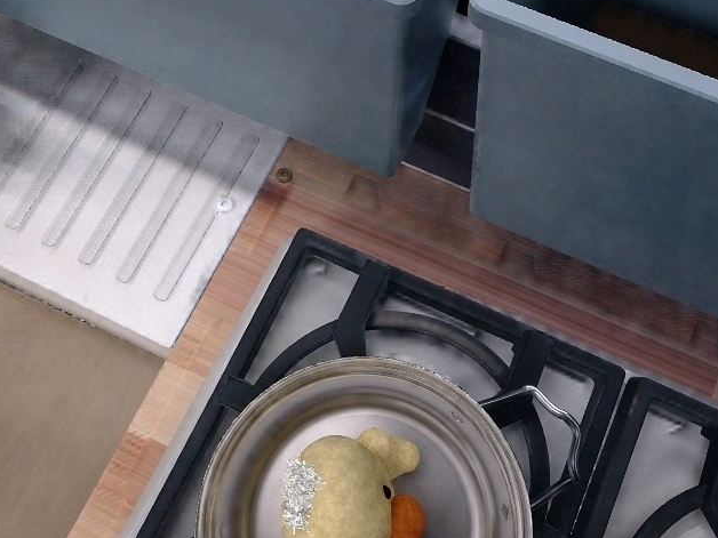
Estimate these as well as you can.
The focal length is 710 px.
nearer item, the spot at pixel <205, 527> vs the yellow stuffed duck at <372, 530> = yellow stuffed duck at <372, 530>
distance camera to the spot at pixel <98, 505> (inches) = 11
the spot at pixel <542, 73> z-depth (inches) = 6
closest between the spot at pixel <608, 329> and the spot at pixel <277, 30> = spot at pixel <277, 30>
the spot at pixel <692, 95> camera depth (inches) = 5
